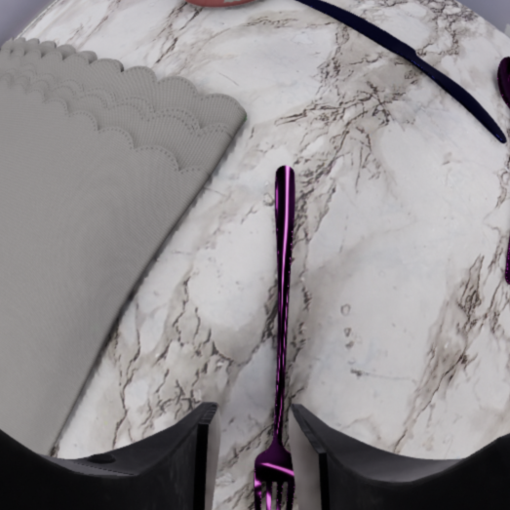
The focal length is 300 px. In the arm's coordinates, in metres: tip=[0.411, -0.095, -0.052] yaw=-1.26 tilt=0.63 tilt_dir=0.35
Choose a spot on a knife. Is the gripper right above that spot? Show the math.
Knife: pixel (451, 89)
Where the gripper would land: (257, 378)
Offset right in the image ~ 0.147 m
Offset up in the image ~ 0.195 m
Image right, in the arm's axes = (cos(yaw), sin(yaw)) = (cos(-1.26), sin(-1.26)) = (0.306, -0.952)
Image up, in the arm's axes = (-sin(yaw), cos(yaw)) = (0.952, 0.306)
Move = offset right * image right + offset up * image up = 0.147 * (0.306, -0.952) + 0.195 * (0.952, 0.306) = (0.231, -0.080) m
New position = tip + move = (0.411, -0.095) + (0.231, -0.080) = (0.642, -0.175) m
Length of the move = sqrt(0.231**2 + (-0.080)**2) = 0.244 m
Lined up (within 0.02 m)? 0.244 >= 0.02, so no
